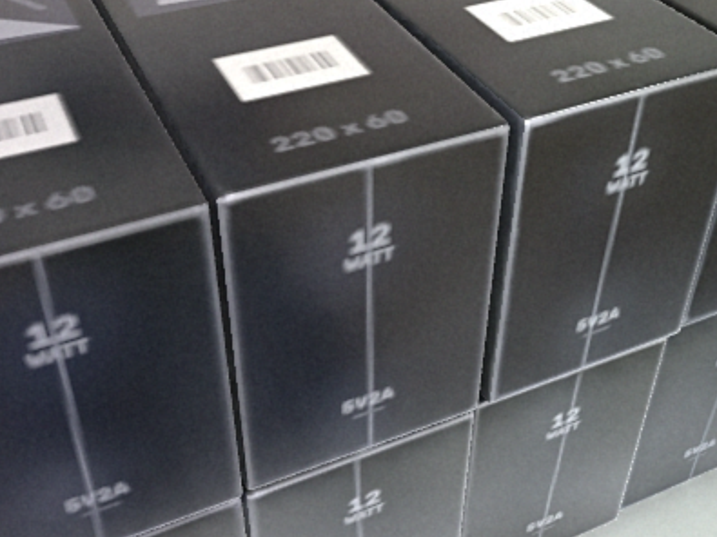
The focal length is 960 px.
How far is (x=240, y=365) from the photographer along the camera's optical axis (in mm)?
237

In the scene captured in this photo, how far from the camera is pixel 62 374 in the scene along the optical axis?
8.40 inches

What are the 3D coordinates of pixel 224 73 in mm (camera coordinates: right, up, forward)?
(-35, 50, 246)

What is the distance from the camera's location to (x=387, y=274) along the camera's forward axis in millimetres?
240

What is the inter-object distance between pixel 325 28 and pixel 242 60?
29 mm

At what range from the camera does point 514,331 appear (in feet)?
0.907

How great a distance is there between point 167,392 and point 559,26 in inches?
5.73

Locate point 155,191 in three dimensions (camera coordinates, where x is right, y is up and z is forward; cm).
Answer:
(-4.4, 1.7, 20.6)

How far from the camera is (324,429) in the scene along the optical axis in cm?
26.6

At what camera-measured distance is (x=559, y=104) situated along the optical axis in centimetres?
23.4

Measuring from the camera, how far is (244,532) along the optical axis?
278mm

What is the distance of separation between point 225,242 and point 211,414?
0.171 ft

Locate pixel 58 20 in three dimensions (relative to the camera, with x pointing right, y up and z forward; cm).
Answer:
(-8.4, 7.0, 26.9)

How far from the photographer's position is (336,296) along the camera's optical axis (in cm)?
23.7

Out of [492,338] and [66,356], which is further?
[492,338]

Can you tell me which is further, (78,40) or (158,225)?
(78,40)

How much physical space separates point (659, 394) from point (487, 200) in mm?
142

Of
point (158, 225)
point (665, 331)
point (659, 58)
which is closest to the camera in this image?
point (158, 225)

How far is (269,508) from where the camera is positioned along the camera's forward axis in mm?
276

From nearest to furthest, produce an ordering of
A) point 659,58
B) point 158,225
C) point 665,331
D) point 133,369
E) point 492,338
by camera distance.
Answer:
point 158,225 → point 133,369 → point 659,58 → point 492,338 → point 665,331

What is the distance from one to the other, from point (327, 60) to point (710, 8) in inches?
4.51

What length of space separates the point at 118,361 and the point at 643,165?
0.145 metres

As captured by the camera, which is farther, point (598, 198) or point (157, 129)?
point (598, 198)
